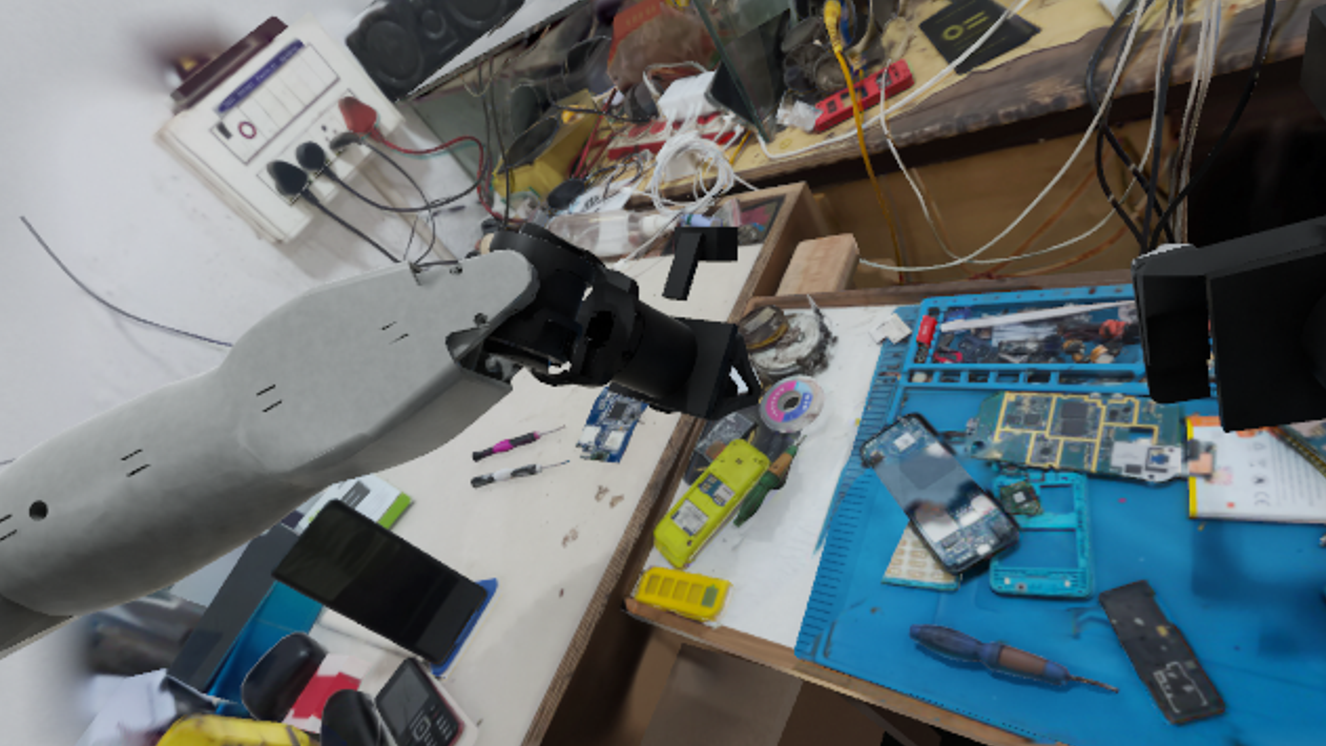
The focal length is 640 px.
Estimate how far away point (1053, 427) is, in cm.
42.7
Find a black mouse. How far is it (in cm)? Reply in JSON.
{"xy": [341, 717], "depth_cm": 57.7}
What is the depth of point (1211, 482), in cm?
36.1
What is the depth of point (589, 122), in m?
1.013
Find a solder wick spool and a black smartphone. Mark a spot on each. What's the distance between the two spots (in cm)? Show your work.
Solder wick spool: at (774, 415), depth ≈ 55.7 cm
Black smartphone: at (425, 612), depth ≈ 58.4 cm
Difference in the image plane ≈ 36.2 cm
Depth difference = 58.4 - 55.7 = 2.7 cm
Total distance = √(difference in the image plane² + depth difference²) = √(36.2² + 2.7²) = 36.3 cm
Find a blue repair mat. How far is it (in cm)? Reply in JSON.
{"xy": [1314, 721], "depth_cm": 29.1}
